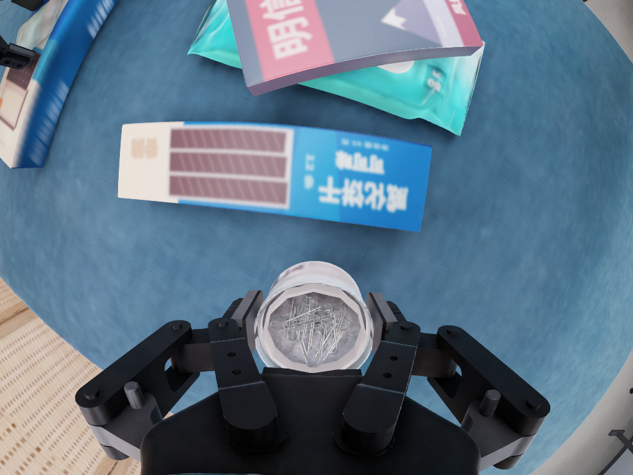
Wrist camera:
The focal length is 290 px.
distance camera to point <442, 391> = 92 mm.
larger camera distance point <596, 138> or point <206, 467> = Point <596, 138>.
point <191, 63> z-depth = 192 mm.
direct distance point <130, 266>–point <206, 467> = 239 mm.
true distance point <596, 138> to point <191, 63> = 419 mm.
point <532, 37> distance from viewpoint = 178 mm.
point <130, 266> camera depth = 227 mm.
